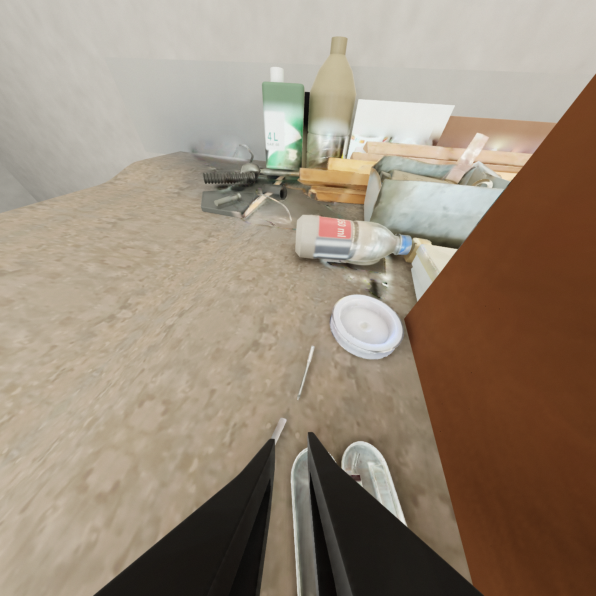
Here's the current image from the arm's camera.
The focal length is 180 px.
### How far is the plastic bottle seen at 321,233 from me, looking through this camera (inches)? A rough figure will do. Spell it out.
Ten inches.

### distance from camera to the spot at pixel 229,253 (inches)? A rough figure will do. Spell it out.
Thirteen inches.

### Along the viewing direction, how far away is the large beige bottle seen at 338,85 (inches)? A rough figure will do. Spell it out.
Eighteen inches.

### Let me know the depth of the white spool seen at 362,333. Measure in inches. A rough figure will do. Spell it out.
Eight inches.

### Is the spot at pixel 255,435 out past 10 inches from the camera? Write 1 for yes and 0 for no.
0

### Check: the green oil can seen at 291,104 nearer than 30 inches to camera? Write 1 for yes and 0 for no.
1

